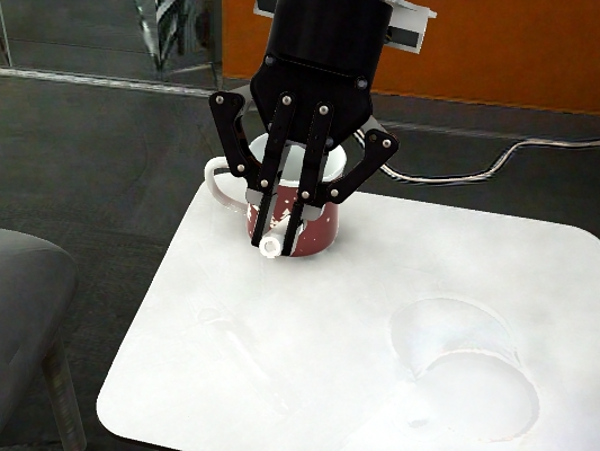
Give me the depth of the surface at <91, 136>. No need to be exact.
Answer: Approximately 2.1 meters
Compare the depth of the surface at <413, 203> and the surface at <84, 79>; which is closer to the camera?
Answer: The surface at <413, 203>
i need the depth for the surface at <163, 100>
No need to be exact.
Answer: Approximately 2.3 meters
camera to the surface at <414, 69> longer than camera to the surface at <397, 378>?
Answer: Yep
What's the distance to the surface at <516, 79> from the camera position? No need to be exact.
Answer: Approximately 2.1 meters
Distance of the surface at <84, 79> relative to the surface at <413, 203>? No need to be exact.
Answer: Approximately 1.8 meters
